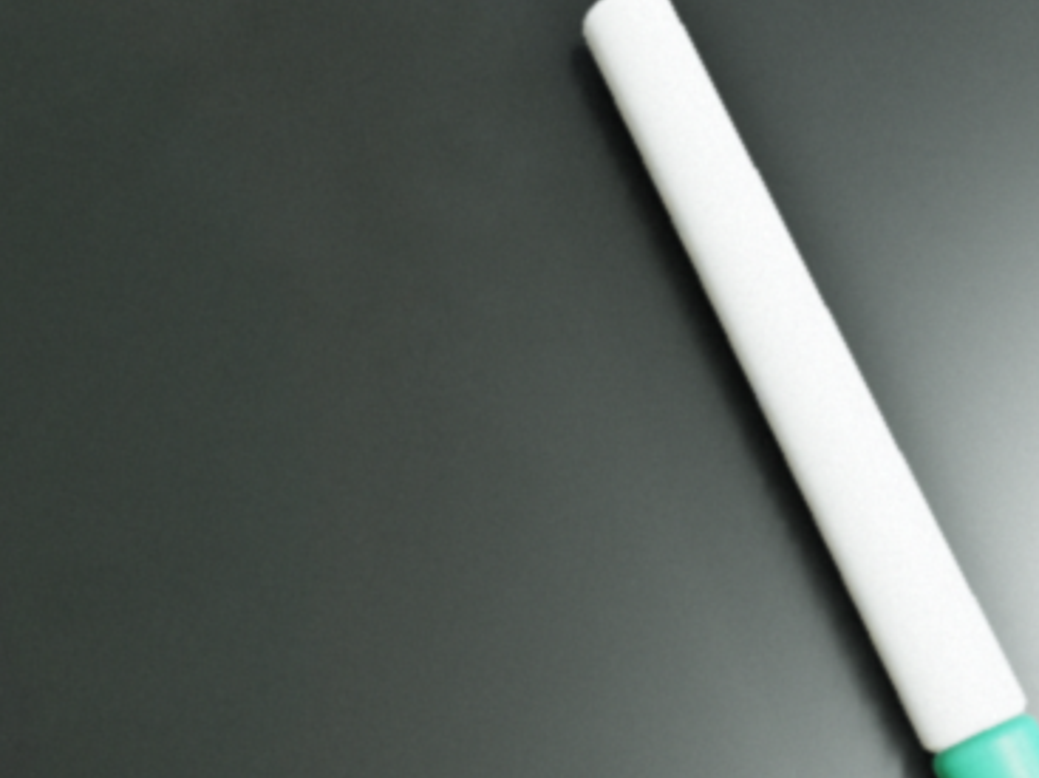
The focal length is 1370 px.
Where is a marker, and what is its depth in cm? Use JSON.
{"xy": [913, 609], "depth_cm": 18.6}
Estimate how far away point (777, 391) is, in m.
0.199
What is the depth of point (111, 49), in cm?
23.5
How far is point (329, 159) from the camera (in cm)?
22.8
